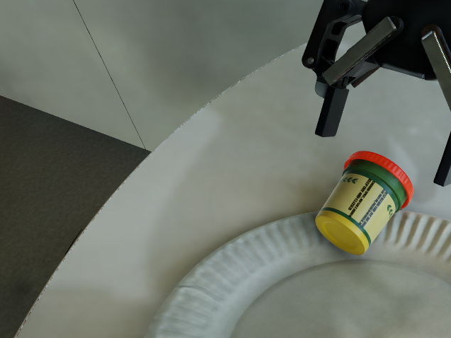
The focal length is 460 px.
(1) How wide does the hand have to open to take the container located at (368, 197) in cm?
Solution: 4.0 cm.
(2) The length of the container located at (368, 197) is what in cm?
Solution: 6.2 cm.
